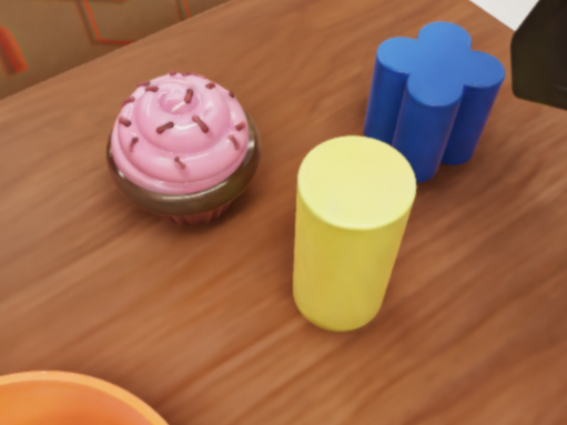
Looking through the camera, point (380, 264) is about 16 cm away.
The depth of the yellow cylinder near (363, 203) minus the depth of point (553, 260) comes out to -6 cm.
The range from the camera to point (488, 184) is 23 cm.
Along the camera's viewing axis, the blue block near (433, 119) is 20 cm out.
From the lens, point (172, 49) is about 27 cm away.
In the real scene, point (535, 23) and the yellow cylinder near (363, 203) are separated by 6 cm, point to point.
